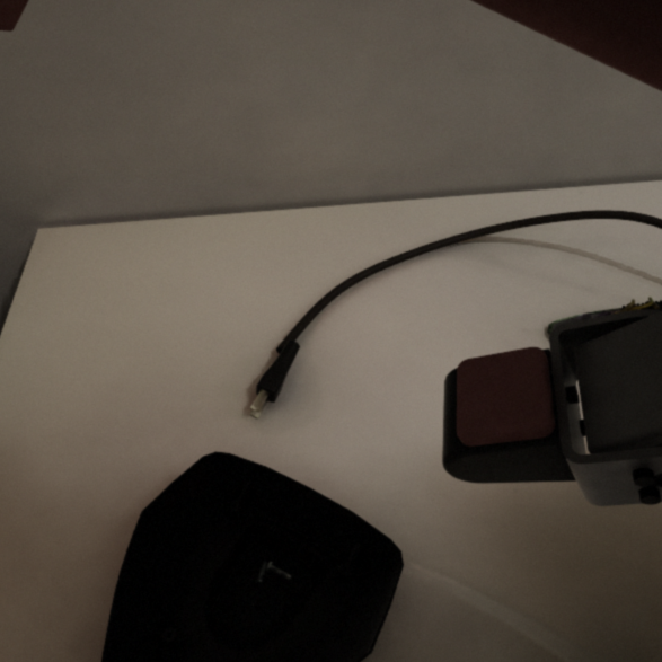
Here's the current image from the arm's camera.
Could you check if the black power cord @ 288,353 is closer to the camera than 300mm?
no

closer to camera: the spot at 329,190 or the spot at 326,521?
the spot at 326,521

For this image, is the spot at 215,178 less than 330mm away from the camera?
no

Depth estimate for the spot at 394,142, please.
615mm

